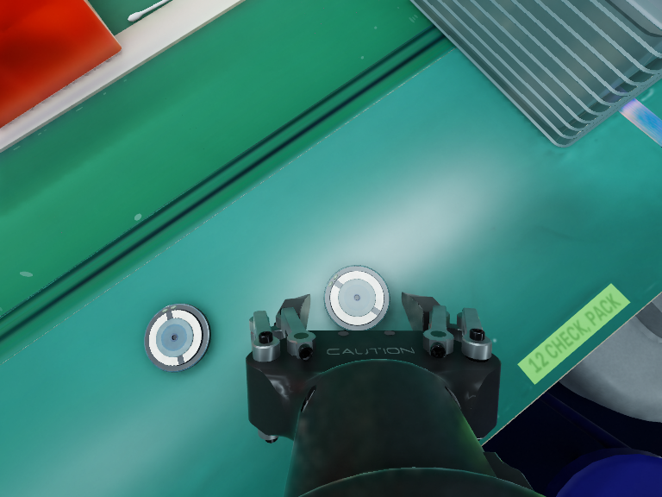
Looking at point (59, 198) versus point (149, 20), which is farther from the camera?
point (149, 20)

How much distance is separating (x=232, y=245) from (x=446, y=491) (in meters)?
0.245

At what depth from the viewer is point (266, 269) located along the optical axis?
10.09 inches

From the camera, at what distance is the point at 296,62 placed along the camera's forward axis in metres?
0.295

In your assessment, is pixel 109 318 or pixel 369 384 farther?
pixel 109 318

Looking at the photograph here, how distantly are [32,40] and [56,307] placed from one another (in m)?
0.212

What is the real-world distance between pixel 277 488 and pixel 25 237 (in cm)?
28.9

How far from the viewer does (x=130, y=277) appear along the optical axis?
259 mm

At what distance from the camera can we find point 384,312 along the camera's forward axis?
239 mm

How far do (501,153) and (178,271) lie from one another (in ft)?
0.935

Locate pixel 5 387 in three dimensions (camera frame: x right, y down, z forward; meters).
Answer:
(-0.251, 0.107, 0.245)

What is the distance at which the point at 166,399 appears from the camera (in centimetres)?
23.9

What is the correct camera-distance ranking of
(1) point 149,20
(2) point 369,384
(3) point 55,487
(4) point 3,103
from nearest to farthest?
(2) point 369,384
(3) point 55,487
(4) point 3,103
(1) point 149,20

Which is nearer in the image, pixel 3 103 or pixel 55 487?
pixel 55 487

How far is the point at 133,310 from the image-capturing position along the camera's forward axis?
25.4 cm

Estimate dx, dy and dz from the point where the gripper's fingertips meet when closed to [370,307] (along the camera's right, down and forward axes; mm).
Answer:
(11, 9, 4)

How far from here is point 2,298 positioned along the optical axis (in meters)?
0.261

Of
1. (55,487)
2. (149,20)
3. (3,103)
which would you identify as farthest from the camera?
(149,20)

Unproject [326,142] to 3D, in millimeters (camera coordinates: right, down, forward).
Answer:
(-4, -92, 276)

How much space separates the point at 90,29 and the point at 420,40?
0.288 m

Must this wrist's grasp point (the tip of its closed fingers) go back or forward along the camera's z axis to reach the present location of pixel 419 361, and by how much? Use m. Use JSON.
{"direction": "back", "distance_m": 0.120}

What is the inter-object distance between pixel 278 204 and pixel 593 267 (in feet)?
0.831

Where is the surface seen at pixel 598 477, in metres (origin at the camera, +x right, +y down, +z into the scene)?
(0.402, 0.344, 0.479)

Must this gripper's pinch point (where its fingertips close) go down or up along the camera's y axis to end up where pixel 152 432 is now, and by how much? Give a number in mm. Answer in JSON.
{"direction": "down", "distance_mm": 101}

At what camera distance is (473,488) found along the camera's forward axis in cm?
3.8

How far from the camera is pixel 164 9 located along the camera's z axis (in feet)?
1.013

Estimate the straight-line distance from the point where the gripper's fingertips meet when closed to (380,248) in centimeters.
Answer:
4.7
